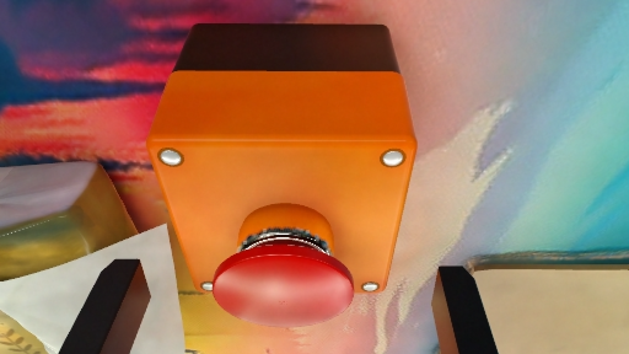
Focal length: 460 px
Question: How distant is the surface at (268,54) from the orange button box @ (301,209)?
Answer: 5 cm

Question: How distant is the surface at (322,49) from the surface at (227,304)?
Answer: 8 cm

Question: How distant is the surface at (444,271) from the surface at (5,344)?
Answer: 21 cm

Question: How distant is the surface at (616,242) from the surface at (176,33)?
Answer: 25 cm

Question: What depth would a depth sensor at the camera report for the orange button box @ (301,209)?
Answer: 13 cm

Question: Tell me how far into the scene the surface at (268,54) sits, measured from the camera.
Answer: 14 cm

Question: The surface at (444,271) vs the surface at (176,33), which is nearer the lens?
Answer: The surface at (444,271)

